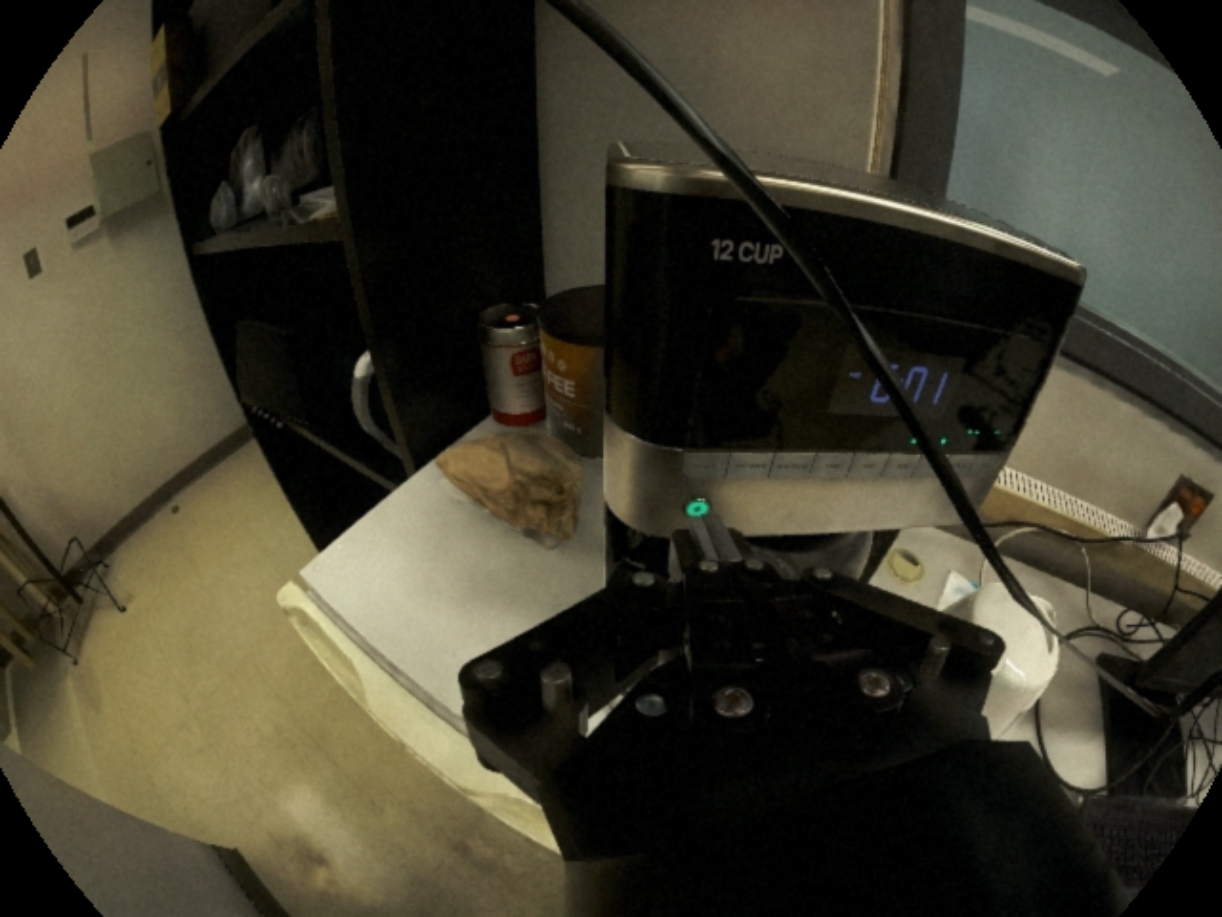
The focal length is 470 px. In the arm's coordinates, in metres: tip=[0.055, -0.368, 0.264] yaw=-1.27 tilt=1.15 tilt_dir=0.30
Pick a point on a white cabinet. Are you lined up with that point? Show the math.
White cabinet: pixel (361, 661)
Where the gripper would land, going straight down: (650, 734)
Error right in the picture ≈ -0.257 m
Error up in the picture ≈ 0.043 m
Picture right, in the arm's axes = (cos(yaw), sin(yaw)) = (cos(-1.27), sin(-1.27)) = (0.296, -0.955)
Picture up, in the arm's axes = (-sin(yaw), cos(yaw)) = (0.955, 0.296)
Move = error right × picture right + error up × picture up = -0.257 × (0.296, -0.955) + 0.043 × (0.955, 0.296) = (-0.035, 0.258) m
Goal = tip + move = (0.055, -0.368) + (-0.035, 0.258) = (0.020, -0.110) m
Distance to move = √((-0.035)² + 0.258²) = 0.260 m
Lined up (within 0.02 m)? 0.260 ≥ 0.02, so no
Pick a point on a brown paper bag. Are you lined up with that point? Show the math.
Brown paper bag: pixel (541, 470)
Where the gripper would land, going straight down: (650, 734)
Error right in the picture ≈ -0.105 m
Error up in the picture ≈ 0.236 m
Picture right, in the arm's axes = (cos(yaw), sin(yaw)) = (cos(-1.27), sin(-1.27)) = (0.296, -0.955)
Picture up, in the arm's axes = (-sin(yaw), cos(yaw)) = (0.955, 0.296)
Move = error right × picture right + error up × picture up = -0.105 × (0.296, -0.955) + 0.236 × (0.955, 0.296) = (0.194, 0.170) m
Goal = tip + move = (0.055, -0.368) + (0.194, 0.170) = (0.249, -0.198) m
Distance to move = √(0.194² + 0.170²) = 0.258 m
Lined up (within 0.02 m)? 0.258 ≥ 0.02, so no
